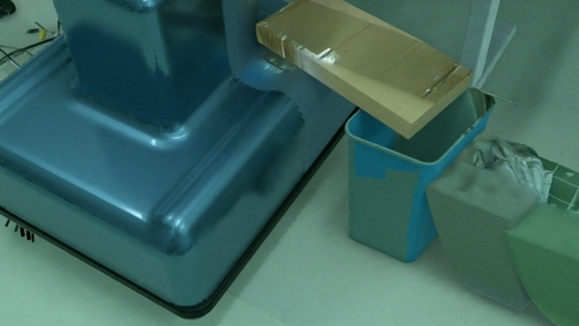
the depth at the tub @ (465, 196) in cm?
Along the camera's viewing axis, the tub @ (465, 196) is 132 cm out.
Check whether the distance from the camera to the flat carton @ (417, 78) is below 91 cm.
No
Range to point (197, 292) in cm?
The camera sees point (197, 292) at a depth of 131 cm.
